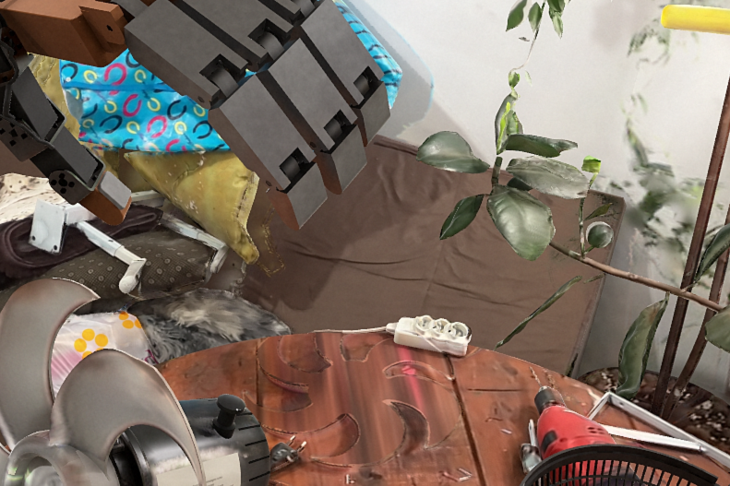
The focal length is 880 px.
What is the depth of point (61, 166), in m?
0.591
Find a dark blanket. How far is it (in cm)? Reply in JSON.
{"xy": [0, 250], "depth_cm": 161.2}
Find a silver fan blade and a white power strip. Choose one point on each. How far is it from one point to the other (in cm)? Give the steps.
Silver fan blade: at (65, 457), depth: about 54.5 cm
White power strip: at (449, 331), depth: about 127.2 cm
Offset across the image: about 31.5 cm
Depth offset = 127.2 - 54.5 = 72.7 cm
Straight-line distance = sqrt(offset across the image^2 + depth offset^2) = sqrt(31.5^2 + 72.7^2) = 79.2 cm
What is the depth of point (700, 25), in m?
0.658
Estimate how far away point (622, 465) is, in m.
1.020
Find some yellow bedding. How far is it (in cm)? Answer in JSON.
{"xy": [214, 206], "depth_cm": 170.1}
